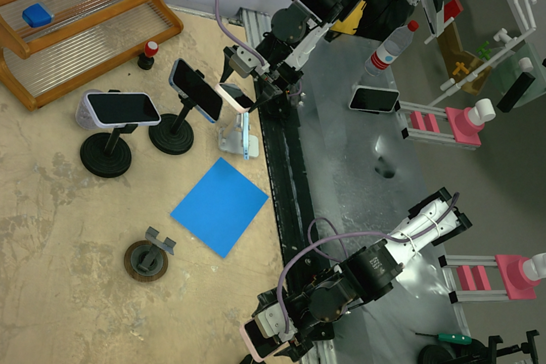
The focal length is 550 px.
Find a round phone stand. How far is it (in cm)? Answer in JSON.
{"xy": [145, 260], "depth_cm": 114.7}
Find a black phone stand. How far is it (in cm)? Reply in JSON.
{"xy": [166, 141], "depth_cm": 132.3}
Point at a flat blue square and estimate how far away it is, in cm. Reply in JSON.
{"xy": [227, 189], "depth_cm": 136.0}
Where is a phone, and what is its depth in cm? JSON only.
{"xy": [235, 97], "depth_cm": 109.9}
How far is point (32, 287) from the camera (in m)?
1.055
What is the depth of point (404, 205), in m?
1.609
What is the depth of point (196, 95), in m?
1.171
